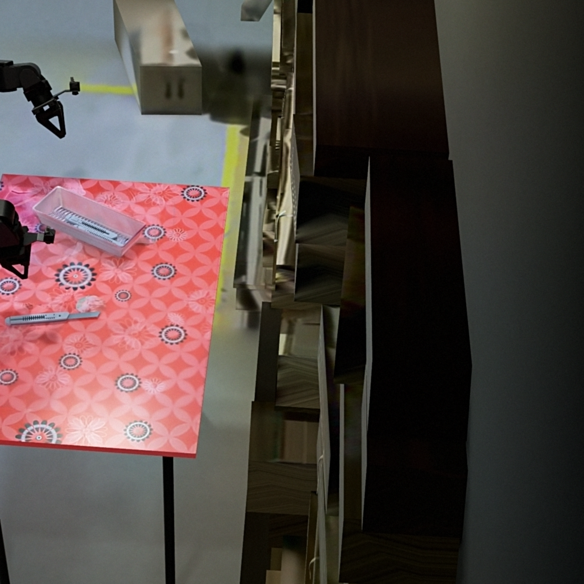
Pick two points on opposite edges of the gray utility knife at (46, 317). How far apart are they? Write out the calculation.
Actual size ≈ 21.3 cm
Edge pixels: (10, 321), (99, 313)
Size in pixels = √((99 − 10)² + (321 − 313)²) = 89 px
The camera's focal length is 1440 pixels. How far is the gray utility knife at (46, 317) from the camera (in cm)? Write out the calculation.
Depth = focal length × actual size ÷ size in pixels = 1440 × 21.3 ÷ 89 = 344.6 cm
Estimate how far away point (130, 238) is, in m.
3.710
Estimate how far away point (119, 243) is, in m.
3.665
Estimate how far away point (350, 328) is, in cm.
268.6
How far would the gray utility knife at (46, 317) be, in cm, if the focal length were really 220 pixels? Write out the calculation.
Depth = focal length × actual size ÷ size in pixels = 220 × 21.3 ÷ 89 = 52.7 cm
